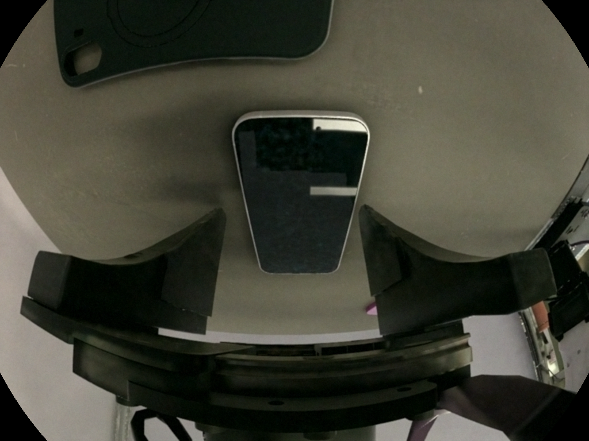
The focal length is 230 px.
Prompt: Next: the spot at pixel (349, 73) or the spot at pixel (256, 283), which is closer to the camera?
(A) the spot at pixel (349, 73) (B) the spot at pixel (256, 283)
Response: (A)

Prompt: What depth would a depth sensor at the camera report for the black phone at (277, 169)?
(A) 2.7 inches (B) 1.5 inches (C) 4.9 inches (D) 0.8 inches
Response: (C)

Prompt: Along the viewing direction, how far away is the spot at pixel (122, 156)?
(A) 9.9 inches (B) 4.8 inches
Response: (B)

